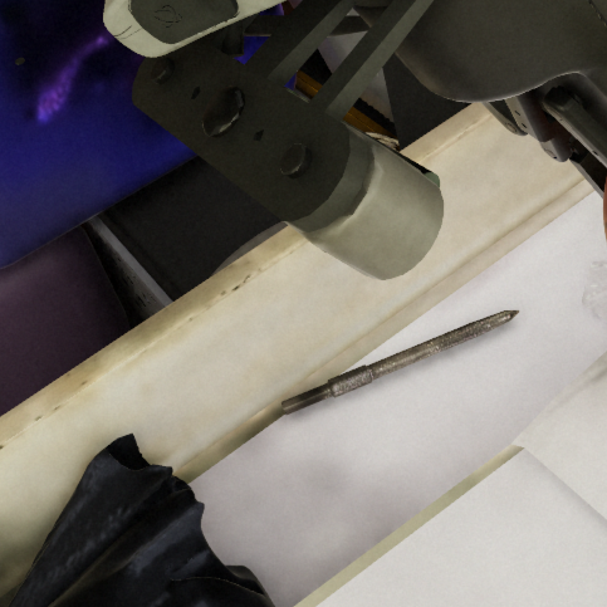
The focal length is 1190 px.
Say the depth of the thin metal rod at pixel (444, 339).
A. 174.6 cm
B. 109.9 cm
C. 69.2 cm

C.

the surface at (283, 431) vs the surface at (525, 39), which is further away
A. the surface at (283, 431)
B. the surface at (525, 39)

A.

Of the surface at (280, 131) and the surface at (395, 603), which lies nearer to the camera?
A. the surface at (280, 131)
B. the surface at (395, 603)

A.

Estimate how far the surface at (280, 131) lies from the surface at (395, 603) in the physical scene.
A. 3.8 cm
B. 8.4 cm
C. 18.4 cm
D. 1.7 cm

C.

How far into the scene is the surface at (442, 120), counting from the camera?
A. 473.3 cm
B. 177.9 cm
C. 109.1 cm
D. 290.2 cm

C.

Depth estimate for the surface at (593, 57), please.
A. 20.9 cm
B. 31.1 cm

B.

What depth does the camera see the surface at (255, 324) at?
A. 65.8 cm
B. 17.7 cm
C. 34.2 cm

A.

